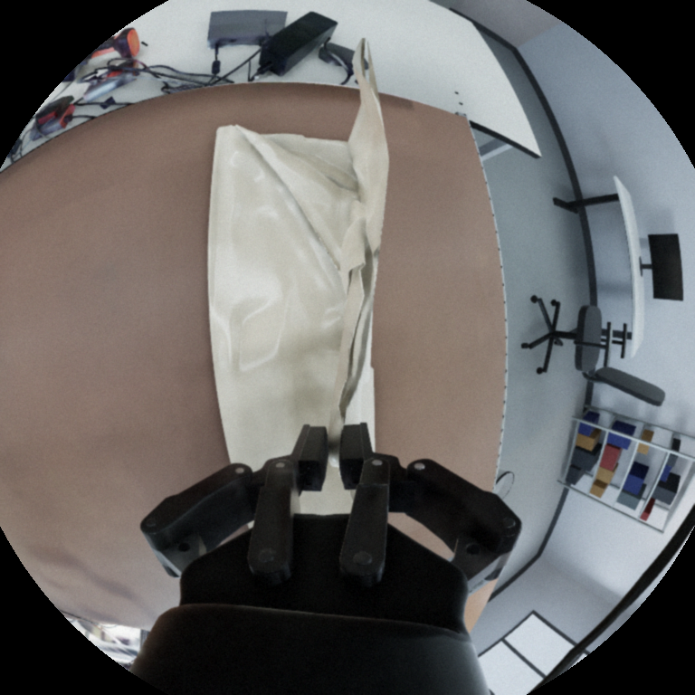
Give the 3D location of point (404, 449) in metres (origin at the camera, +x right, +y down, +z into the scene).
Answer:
(0.104, 0.188, 0.466)

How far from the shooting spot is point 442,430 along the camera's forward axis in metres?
0.494

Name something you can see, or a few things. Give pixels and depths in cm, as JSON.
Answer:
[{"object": "big adapter", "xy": [300, 46], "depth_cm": 25.0}]

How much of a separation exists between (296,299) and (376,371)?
16.7 cm

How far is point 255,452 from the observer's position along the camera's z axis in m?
0.353

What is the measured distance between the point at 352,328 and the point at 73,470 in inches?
20.74

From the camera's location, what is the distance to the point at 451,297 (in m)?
0.458

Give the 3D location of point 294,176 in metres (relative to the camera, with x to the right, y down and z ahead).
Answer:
(-0.069, -0.223, 0.299)

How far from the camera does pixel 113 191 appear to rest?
0.238m

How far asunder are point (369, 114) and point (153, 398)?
0.431 meters

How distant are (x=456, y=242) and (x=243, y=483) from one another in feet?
1.635

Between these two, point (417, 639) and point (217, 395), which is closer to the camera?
point (417, 639)

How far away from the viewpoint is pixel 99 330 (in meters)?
0.264

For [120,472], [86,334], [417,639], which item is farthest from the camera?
[120,472]

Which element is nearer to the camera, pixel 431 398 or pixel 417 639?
pixel 417 639

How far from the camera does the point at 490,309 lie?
502mm

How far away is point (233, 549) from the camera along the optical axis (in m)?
0.062

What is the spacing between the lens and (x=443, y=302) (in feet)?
1.488
